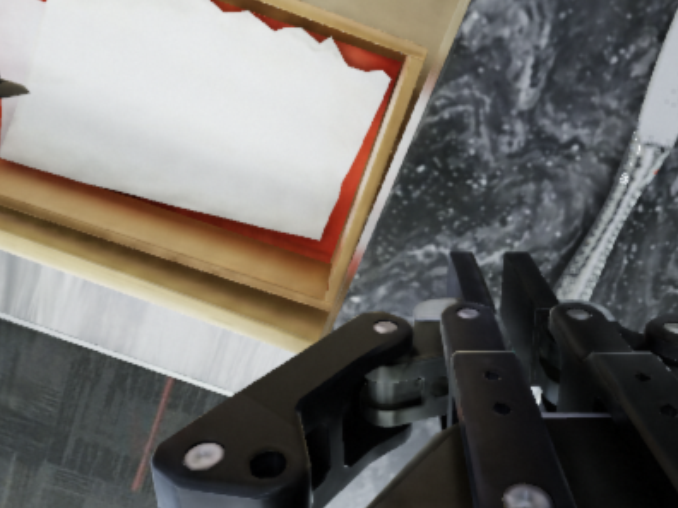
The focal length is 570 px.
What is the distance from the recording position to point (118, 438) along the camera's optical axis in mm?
1363

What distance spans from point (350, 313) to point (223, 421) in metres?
0.14

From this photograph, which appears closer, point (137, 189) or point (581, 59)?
point (581, 59)

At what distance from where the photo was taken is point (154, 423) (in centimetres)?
134.0

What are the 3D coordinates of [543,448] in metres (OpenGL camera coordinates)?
(0.028, -0.027, -0.078)

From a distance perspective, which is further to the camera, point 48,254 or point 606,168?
point 48,254

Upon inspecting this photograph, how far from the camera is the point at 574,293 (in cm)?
21.1

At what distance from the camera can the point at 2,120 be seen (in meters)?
0.35

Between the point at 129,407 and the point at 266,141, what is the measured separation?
1.15m

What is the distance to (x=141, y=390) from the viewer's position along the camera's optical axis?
130.9 centimetres

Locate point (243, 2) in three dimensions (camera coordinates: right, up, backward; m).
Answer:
(-0.054, 0.144, -0.323)

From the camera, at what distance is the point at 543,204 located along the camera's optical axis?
0.688 feet

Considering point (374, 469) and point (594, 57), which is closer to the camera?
point (594, 57)

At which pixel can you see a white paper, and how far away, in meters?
(154, 96), 0.342 meters

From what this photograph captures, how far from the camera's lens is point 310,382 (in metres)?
0.10

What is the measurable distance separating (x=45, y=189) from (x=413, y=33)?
23.5 cm

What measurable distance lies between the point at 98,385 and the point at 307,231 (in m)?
1.12

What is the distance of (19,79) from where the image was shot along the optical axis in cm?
34.4
